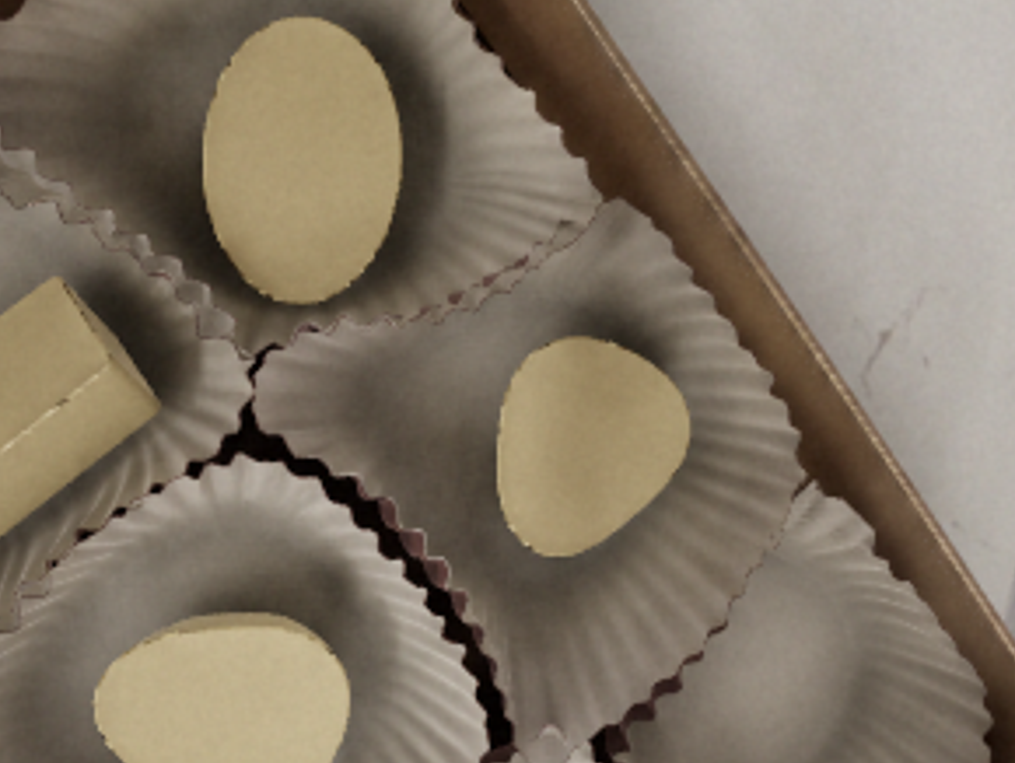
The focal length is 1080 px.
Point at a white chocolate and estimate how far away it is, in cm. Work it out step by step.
Pixel: (323, 110)
Edge pixels: (302, 17), (302, 303)
Span in pixels = 303 − 17 = 286 px
Actual span ≈ 4.1 cm
Distance = focal length × actual span / span in pixels = 1080 × 4.1 / 286 = 15.5 cm
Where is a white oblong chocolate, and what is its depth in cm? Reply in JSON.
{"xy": [1, 421], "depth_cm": 14.3}
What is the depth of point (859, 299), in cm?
20.4
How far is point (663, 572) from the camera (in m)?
0.182
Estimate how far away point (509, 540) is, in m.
0.187
